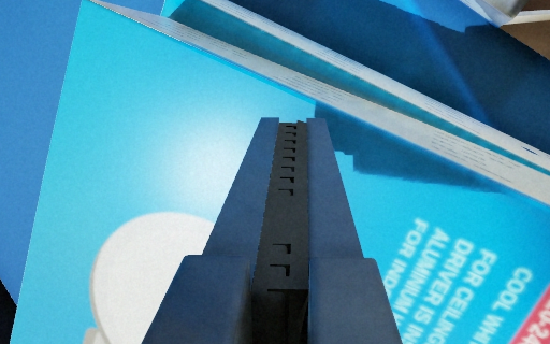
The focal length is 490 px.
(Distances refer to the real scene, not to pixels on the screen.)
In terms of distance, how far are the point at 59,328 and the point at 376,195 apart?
0.104 metres

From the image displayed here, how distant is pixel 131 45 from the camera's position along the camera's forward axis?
4.68 inches

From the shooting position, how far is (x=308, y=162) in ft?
0.239

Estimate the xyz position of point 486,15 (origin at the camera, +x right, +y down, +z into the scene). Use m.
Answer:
(0.065, -0.048, 0.149)

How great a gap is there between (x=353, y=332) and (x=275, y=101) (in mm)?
82

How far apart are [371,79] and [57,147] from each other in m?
0.091

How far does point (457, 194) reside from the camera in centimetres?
10.2

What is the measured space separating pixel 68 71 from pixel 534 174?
12.2cm

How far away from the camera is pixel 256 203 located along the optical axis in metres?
0.060

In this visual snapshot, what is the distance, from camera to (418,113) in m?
0.137

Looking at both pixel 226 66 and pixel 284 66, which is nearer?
pixel 226 66

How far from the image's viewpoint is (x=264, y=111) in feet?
0.367

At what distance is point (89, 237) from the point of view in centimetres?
13.5

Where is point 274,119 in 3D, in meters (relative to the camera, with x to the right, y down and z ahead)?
(0.000, -0.010, 0.093)

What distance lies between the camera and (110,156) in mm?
127

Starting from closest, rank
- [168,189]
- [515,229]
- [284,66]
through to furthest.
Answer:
[515,229]
[168,189]
[284,66]

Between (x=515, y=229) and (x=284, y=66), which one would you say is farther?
(x=284, y=66)

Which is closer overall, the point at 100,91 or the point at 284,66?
the point at 100,91

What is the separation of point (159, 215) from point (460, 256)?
0.074 metres

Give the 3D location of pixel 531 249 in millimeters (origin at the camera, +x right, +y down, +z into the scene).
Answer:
(54, 16, 100)

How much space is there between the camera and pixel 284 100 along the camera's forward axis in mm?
110

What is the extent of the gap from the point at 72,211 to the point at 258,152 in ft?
0.262

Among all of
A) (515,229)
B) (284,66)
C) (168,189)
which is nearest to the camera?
(515,229)
